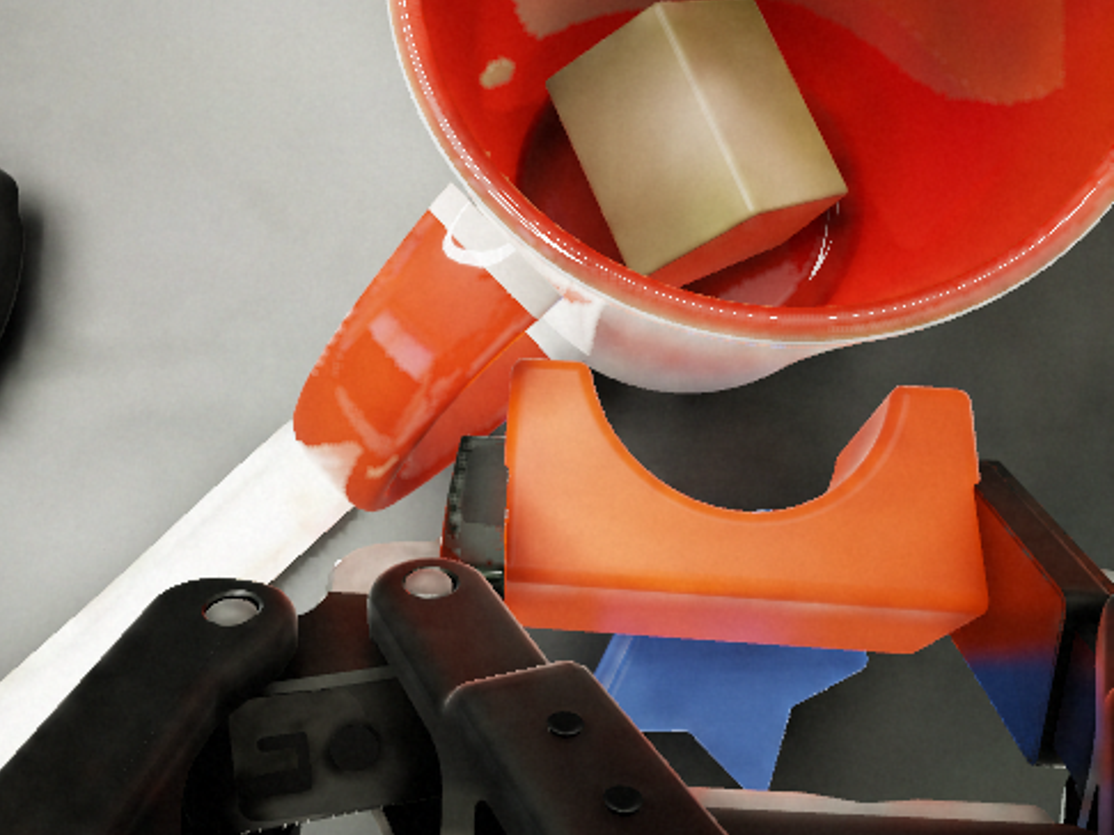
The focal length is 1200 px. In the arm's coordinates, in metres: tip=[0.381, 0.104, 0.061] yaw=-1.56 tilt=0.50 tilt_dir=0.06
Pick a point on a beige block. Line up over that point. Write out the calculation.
Beige block: at (670, 81)
Spot straight below the gripper: (672, 508)
Gap right in the image ≈ -0.006 m
Gap up in the image ≈ 0.068 m
Image right, in the arm's axes = (cos(yaw), sin(yaw)) = (cos(-1.56), sin(-1.56)) = (0.011, -1.000)
Image up, in the arm's axes = (-sin(yaw), cos(yaw)) = (1.000, 0.011)
Move = gap right × image right + gap up × image up = -0.006 × (0.011, -1.000) + 0.068 × (1.000, 0.011) = (0.068, 0.007) m
New position = tip + move = (0.381, 0.104) + (0.068, 0.007) = (0.449, 0.111) m
Length of the move = √(0.068² + 0.007²) = 0.068 m
Already lined up (within 0.02 m)? 0.068 ≥ 0.02, so no
